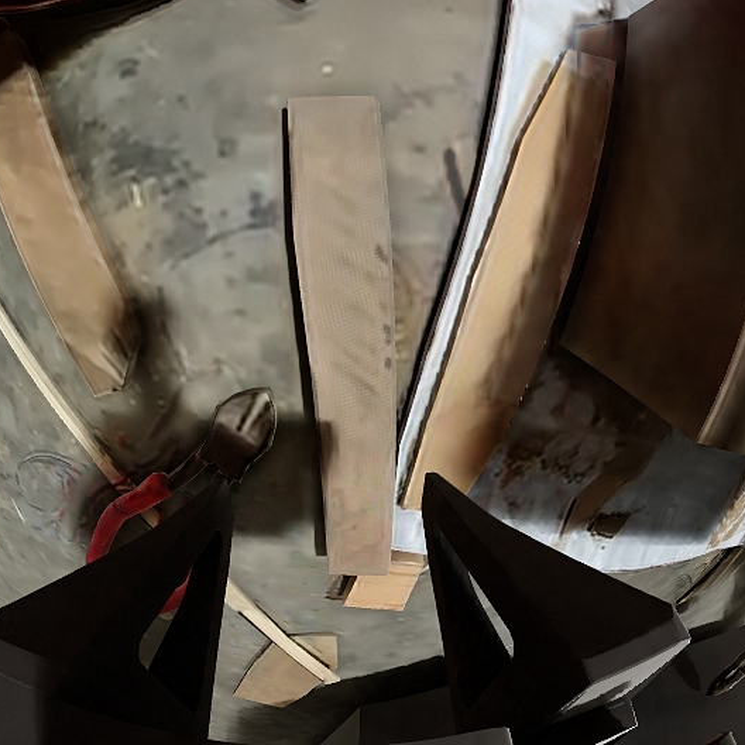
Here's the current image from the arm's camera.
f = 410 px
Prompt: How far should the jaws open to grab the wooden slat at (x=328, y=192)?
Response: 36mm.

Prompt: Depth to the red handled pliers at (x=243, y=422), please.
Response: 185mm.

Prompt: In three-dimensional space, how far apart are the red handled pliers at (x=243, y=422) and the small light wood block at (x=361, y=596)?
Response: 134mm.

Prompt: What's the depth of the small light wood block at (x=361, y=596) in this frame?
Response: 211mm.

